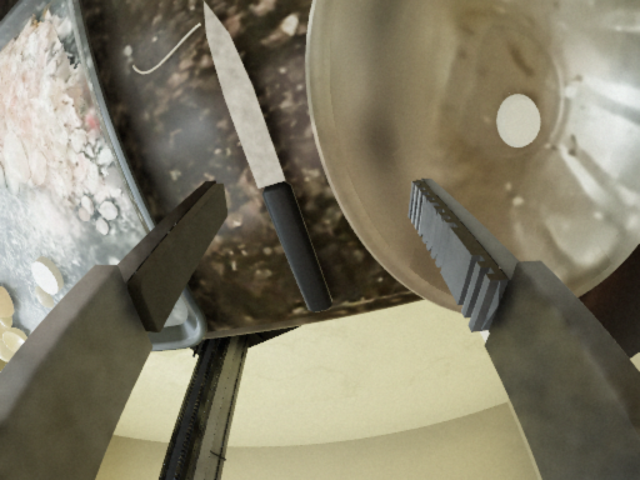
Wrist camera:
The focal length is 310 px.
Question: What is the depth value of the knife at 246,108? Answer in a sentence.
Answer: Seen from the camera, the knife at 246,108 lies at a depth of 16.3cm.

Question: Looking at the picture, what's the actual width of the knife at 246,108? Answer in a sentence.
Answer: The estimated width of the knife at 246,108 is 1.8cm.

